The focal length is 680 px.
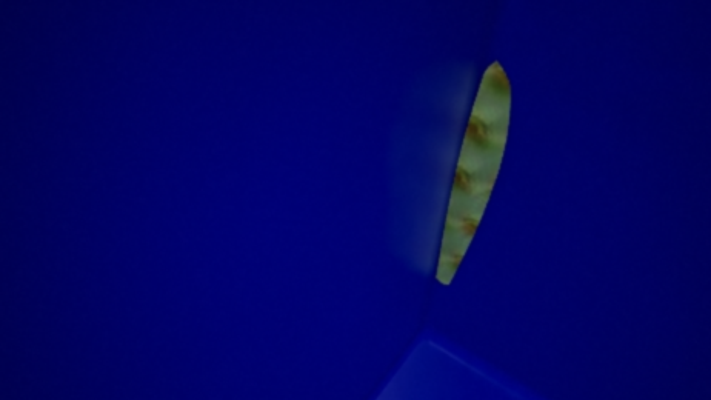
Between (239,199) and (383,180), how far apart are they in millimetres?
209

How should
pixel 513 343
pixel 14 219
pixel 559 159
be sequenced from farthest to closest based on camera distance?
pixel 513 343, pixel 559 159, pixel 14 219

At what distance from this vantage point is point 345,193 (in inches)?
21.40

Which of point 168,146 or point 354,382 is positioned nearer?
point 168,146

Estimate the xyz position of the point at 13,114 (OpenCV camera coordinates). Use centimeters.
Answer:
(-13.3, -3.3, 26.0)

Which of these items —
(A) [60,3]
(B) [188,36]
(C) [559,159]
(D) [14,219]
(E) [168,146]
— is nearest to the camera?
(A) [60,3]

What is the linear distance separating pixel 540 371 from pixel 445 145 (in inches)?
14.08

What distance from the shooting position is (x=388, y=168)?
0.598 m

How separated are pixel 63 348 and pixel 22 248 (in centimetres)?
7.4

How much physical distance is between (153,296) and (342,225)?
8.33 inches

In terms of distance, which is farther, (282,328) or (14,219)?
(282,328)

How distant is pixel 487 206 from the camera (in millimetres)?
796

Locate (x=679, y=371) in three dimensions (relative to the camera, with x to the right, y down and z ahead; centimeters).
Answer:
(34.9, 18.5, 75.3)

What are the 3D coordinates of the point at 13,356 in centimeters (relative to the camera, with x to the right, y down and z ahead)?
(-16.2, 7.4, 31.4)

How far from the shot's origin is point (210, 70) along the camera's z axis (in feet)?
1.128

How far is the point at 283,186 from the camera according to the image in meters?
0.456

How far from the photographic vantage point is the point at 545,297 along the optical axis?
0.814 metres

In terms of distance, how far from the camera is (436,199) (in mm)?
762

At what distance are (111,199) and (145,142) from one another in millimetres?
32

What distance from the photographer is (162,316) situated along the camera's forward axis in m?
0.402

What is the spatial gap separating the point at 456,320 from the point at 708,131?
0.431 metres

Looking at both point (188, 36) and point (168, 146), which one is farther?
point (168, 146)

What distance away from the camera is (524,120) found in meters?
0.704
